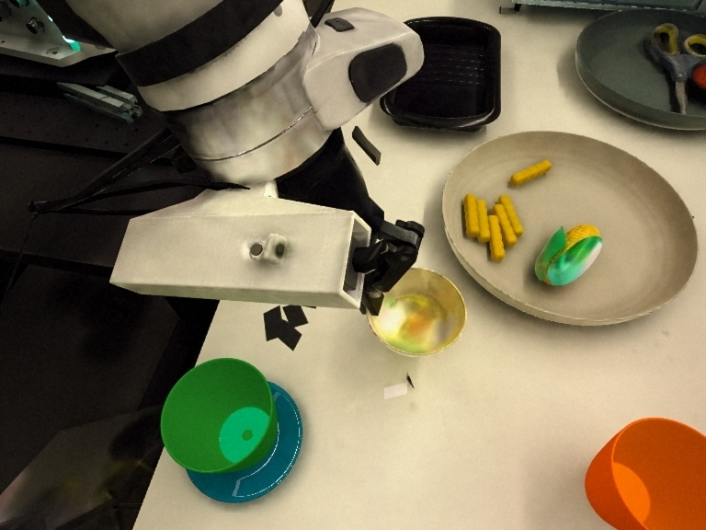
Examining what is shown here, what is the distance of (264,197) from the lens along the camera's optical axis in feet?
0.67

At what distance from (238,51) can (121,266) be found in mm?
121

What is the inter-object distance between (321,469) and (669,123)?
56.8 centimetres

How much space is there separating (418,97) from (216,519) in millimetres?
550

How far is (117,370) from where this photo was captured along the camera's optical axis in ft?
4.00

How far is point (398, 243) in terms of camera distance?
0.28 metres

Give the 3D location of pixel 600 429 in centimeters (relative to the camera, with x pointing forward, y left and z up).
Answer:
(36.8, -20.8, -13.8)

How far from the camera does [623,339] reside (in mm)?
411

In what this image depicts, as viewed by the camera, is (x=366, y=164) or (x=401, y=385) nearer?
(x=401, y=385)

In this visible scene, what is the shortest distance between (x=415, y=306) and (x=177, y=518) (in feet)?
0.84

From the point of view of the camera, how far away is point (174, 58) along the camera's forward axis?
0.17m

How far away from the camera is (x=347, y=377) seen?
1.313ft

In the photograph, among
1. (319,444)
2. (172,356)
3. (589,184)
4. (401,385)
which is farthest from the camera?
(172,356)

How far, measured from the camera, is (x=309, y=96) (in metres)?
0.20

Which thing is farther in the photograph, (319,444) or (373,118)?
(373,118)

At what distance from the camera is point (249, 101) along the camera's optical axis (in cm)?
18.5

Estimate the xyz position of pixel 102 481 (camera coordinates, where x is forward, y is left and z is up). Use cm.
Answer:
(100.2, 57.2, -49.5)
